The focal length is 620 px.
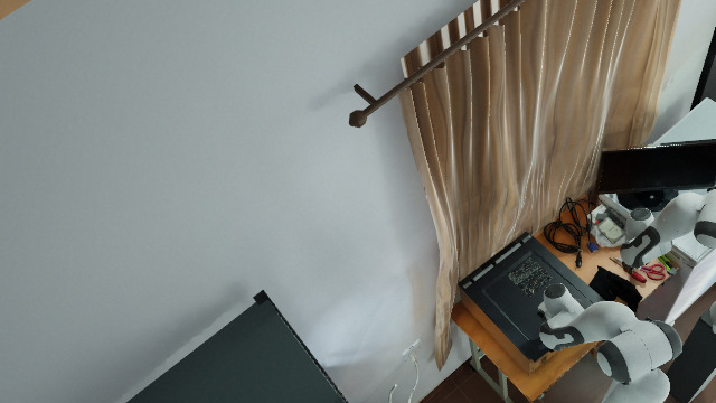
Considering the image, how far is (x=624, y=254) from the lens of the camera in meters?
2.21

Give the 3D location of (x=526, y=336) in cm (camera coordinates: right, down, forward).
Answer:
(62.8, 50.3, 232.9)

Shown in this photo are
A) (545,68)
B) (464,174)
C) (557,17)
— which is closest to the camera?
(557,17)

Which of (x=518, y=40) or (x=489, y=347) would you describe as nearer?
(x=518, y=40)

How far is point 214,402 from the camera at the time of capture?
153.8 centimetres

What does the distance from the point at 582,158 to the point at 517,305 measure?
0.62 m

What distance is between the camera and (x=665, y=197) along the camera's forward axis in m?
2.58

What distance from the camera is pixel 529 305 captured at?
2.39 meters

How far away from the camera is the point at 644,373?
1.63m

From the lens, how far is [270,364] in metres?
1.56

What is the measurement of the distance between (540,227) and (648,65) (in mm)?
832

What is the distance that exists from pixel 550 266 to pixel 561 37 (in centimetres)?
103.2

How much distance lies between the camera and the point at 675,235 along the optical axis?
2007 millimetres

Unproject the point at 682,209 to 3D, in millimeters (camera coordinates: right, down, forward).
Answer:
(992, 26, 1904)

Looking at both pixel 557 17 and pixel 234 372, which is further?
pixel 557 17

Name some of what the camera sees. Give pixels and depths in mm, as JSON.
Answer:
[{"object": "dark computer casing", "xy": [495, 296], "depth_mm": 2446}, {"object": "computer case", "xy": [473, 306], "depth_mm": 2499}]

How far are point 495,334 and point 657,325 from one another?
891mm

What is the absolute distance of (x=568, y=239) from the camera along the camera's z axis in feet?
8.88
